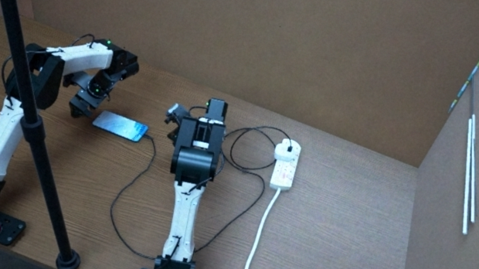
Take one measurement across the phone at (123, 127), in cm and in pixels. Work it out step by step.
Real span ≈ 15.7 cm
Endpoints: (97, 117), (143, 135)
Apparent span = √((143 - 97)² + (135 - 117)²) = 49 px
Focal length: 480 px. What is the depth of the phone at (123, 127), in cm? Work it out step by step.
Distance from the camera = focal length × real span / apparent span = 480 × 15.7 / 49 = 153.8 cm
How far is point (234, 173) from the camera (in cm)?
149.1
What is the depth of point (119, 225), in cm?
128.0
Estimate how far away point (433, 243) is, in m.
1.201
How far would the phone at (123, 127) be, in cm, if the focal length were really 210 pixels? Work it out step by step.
Distance from the camera = focal length × real span / apparent span = 210 × 15.7 / 49 = 67.3 cm
